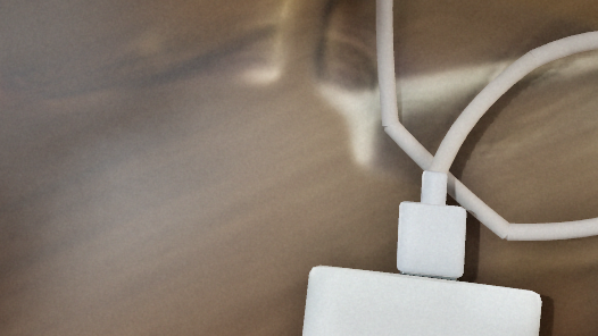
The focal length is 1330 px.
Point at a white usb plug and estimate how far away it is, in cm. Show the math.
Position in the image: (437, 250)
Opposite edges: (399, 223), (465, 226)
Size in the image = √((465 - 399)² + (226 - 223)²) = 66 px
Physical size ≈ 1.4 cm
Distance = focal length × physical size / size in the image = 1330 × 1.4 / 66 = 28.2 cm
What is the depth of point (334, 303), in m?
0.280
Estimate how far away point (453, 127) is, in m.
0.294
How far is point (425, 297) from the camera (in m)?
0.280
